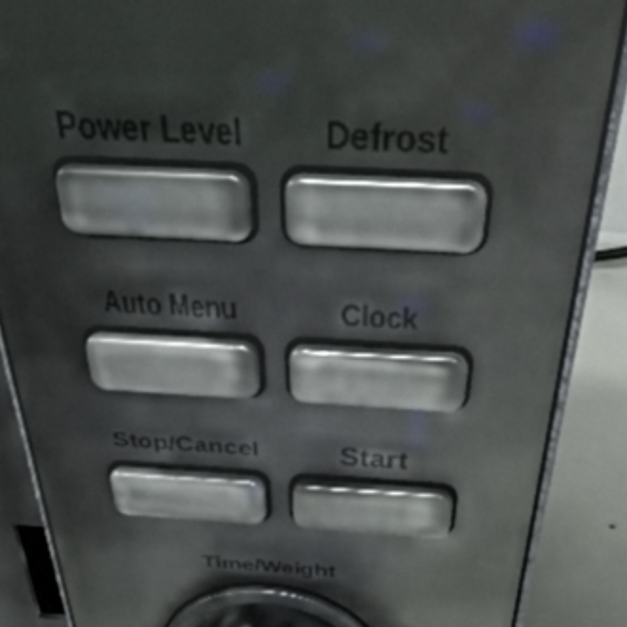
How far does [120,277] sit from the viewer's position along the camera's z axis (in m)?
0.109

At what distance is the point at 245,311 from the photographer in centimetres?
10.9

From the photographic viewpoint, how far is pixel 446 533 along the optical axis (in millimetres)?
118

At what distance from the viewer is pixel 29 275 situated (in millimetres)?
110

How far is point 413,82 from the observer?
0.094 m

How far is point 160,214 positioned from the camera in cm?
10.2

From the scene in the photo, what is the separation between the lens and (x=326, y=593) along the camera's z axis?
0.129m

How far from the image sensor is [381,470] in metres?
0.117

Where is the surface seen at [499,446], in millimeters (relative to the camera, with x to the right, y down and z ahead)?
(25, 18, 113)

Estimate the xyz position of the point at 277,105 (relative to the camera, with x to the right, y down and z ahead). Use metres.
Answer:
(-0.004, -0.022, 0.097)

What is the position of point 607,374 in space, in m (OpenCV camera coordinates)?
(0.138, 0.030, 0.395)

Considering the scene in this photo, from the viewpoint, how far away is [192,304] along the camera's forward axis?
109 mm
